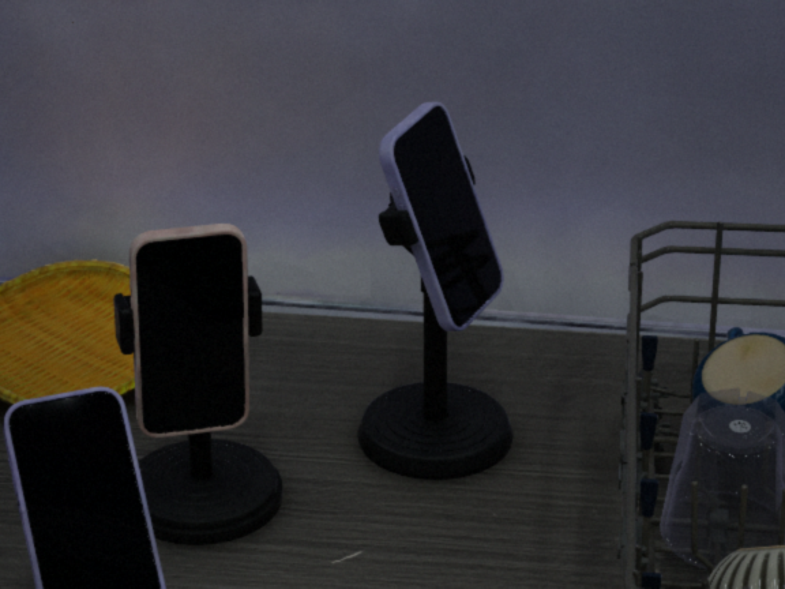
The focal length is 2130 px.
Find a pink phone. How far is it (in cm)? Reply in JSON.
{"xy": [173, 280], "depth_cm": 137.1}
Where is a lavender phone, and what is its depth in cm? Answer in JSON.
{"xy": [70, 505], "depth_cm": 129.0}
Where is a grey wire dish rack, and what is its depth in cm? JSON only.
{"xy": [645, 387], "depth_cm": 147.6}
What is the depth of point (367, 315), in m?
1.764
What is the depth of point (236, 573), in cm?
143.7
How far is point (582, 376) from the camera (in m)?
1.654
